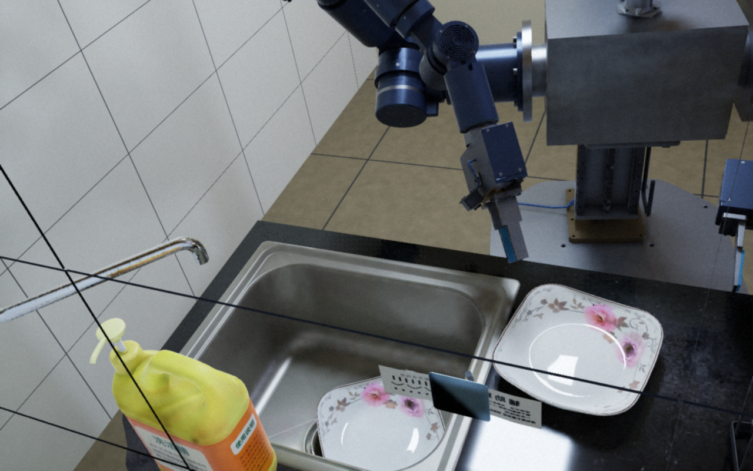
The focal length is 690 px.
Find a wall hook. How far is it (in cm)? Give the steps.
Pixel: (451, 390)
Opposite edges: (380, 371), (541, 411)
Apparent size = √((541 − 380)² + (411 − 371)²) = 166 px
Actual size ≈ 11.1 cm
Distance = focal length × actual size / apparent size = 690 × 11.1 / 166 = 46.1 cm
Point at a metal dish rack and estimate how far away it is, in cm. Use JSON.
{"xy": [749, 426], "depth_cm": 77.8}
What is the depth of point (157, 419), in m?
0.69
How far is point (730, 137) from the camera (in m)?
2.48
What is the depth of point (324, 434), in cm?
104.4
